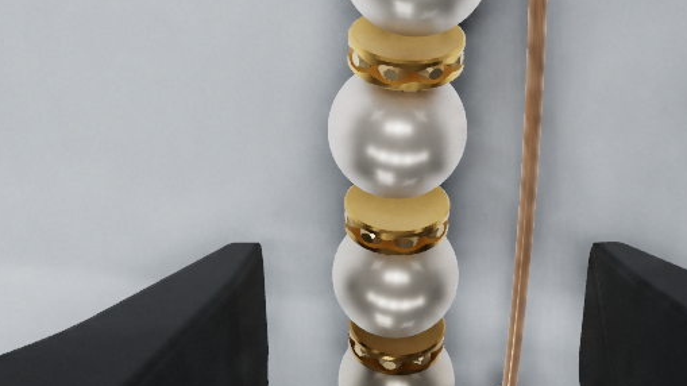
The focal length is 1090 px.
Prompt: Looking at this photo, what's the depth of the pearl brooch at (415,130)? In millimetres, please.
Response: 82 millimetres

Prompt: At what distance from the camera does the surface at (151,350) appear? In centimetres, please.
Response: 5.8 centimetres

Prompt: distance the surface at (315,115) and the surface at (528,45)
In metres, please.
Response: 0.020 metres

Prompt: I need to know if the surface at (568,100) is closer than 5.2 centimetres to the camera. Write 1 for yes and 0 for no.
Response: 0

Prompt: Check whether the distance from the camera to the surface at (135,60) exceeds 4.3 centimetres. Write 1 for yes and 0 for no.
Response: 1

